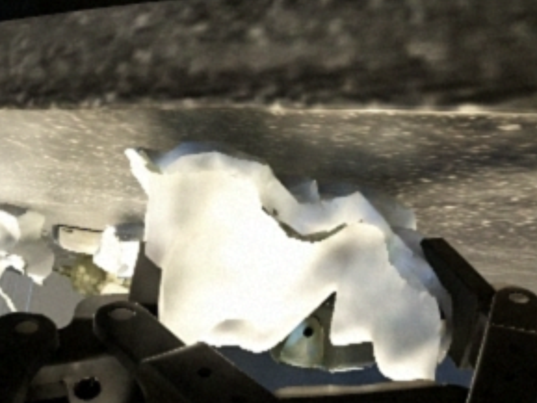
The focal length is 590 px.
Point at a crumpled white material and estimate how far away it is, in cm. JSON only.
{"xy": [277, 259], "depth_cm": 15.4}
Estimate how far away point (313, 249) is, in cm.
15.3
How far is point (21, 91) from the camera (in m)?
0.184
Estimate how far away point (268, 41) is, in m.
0.147
